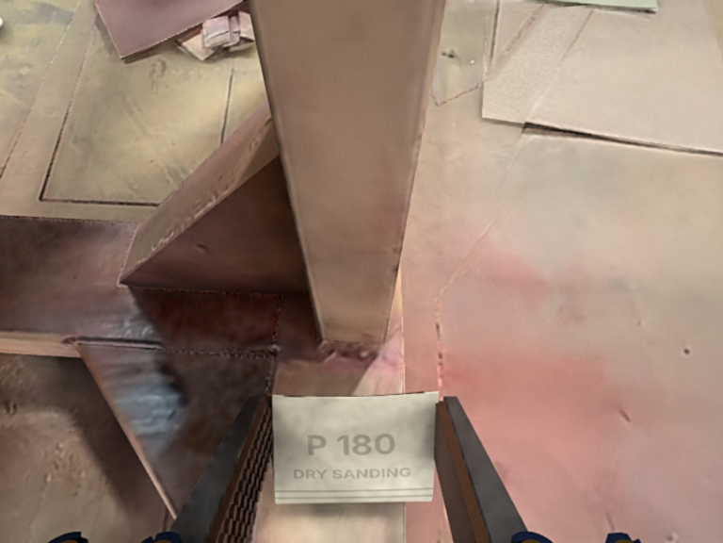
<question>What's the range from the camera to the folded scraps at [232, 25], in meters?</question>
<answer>0.341 m</answer>
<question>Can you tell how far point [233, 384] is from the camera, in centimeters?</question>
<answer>17.6 cm</answer>
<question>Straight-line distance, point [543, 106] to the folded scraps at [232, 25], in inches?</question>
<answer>9.7 in</answer>
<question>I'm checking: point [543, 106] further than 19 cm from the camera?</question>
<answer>yes</answer>
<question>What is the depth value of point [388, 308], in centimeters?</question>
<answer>14.9 cm</answer>
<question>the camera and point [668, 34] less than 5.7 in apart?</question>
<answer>no</answer>
